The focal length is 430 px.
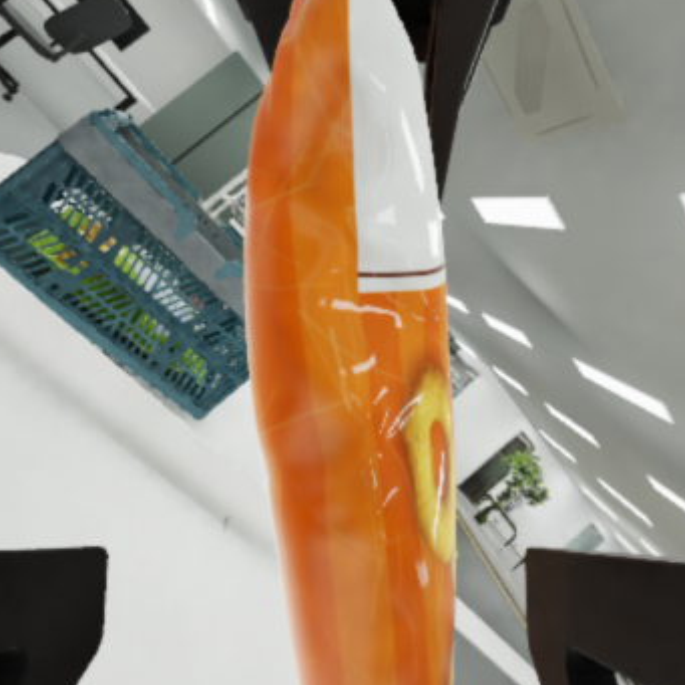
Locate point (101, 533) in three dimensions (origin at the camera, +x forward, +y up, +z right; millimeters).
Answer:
(316, -124, -156)

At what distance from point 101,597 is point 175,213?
407 mm

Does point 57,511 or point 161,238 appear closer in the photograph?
point 57,511

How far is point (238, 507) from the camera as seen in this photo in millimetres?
443

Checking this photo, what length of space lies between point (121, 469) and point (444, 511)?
0.36 meters

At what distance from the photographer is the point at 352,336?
69 millimetres

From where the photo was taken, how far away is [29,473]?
30.3 centimetres

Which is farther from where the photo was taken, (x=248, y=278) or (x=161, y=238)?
(x=161, y=238)

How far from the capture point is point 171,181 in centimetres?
58.9

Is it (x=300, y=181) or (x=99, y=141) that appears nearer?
(x=300, y=181)

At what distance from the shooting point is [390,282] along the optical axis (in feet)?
0.23

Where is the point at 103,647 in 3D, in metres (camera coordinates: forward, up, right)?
(0.265, -0.164, -0.127)

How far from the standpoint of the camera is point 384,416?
7.2 centimetres

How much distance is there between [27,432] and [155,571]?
0.424 ft

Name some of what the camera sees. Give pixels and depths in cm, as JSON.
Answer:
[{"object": "orange snack bag", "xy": [384, 493], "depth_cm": 6.9}, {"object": "dark teal basket", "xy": [129, 157], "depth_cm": 39.6}]

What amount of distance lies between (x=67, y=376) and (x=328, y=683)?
37.2 centimetres

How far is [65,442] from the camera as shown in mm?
346

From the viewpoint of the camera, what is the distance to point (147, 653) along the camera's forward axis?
0.28 m
